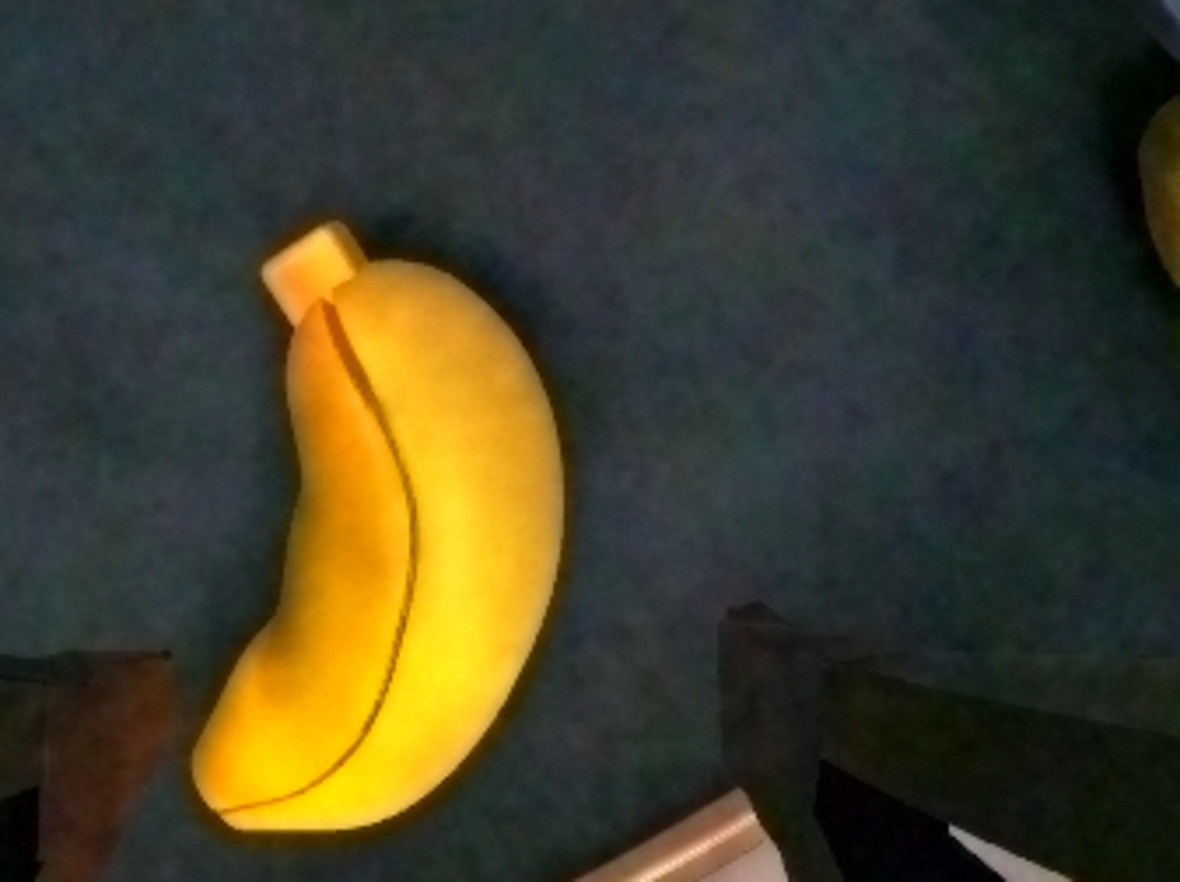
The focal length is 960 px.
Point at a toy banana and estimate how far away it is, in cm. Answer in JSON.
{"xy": [411, 386], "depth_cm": 10.6}
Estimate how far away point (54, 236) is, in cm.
13.2
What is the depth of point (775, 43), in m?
0.124
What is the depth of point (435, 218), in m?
0.132
